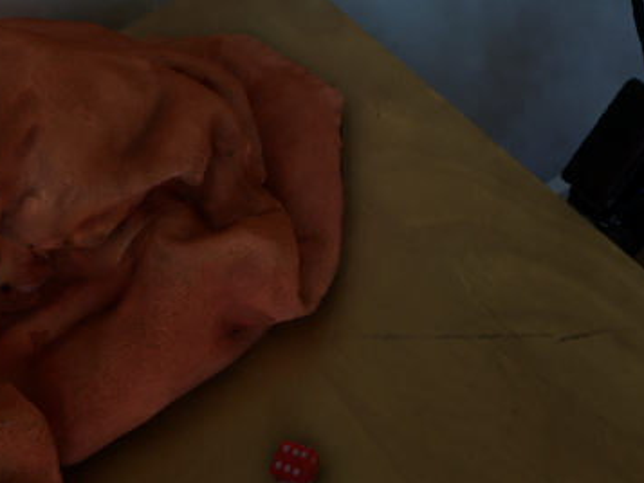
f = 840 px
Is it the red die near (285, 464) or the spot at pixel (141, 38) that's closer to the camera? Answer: The red die near (285, 464)
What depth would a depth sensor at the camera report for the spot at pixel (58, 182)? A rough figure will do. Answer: About 34 centimetres
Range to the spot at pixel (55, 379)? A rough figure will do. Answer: About 37 centimetres
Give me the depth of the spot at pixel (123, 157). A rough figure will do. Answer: About 37 centimetres
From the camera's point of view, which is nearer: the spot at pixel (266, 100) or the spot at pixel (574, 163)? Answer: The spot at pixel (574, 163)
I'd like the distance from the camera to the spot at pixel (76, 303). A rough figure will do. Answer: About 39 centimetres
